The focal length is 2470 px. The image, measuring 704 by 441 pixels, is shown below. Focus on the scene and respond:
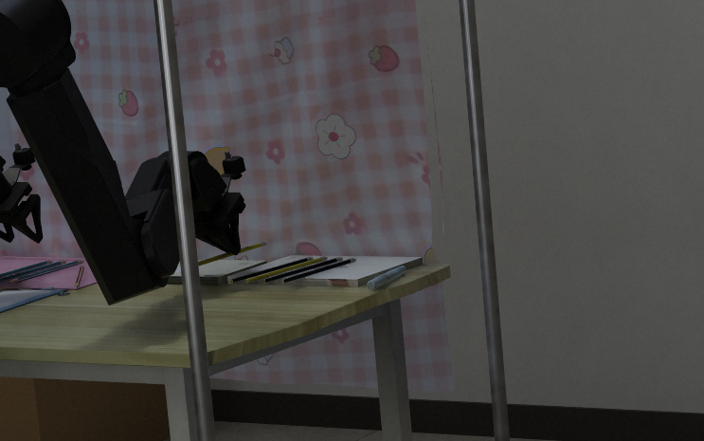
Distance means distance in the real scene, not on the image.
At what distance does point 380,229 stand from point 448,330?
1.927 metres

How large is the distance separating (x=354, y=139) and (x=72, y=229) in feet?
1.985

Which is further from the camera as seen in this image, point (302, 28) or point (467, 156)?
point (467, 156)

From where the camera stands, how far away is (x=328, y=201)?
3.931 m

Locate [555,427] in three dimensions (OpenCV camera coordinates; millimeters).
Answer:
(468, 474, 5685)

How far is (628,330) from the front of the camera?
5558 millimetres

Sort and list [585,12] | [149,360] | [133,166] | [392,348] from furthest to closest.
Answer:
[585,12] → [133,166] → [392,348] → [149,360]

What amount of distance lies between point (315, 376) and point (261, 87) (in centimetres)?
47.8

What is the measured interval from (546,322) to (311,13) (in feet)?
6.328

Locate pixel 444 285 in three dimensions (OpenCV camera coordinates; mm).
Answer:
(217, 153, 5785)

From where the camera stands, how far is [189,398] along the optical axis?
3.437 meters

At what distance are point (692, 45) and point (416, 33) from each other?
1.682 meters

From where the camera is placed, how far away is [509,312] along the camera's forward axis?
5.709m

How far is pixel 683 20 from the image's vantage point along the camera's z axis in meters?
5.357

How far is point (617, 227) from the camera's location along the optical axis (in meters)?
5.527

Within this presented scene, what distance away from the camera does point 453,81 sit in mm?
5677

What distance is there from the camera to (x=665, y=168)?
17.850 ft

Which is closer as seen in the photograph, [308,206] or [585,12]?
[308,206]

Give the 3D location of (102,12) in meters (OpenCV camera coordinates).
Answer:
(-0.413, -0.344, 4.099)

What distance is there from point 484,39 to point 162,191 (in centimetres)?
215.7

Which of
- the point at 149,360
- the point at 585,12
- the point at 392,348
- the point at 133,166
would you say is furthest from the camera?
the point at 585,12

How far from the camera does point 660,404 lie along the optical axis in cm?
554.9

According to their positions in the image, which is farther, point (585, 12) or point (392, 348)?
point (585, 12)
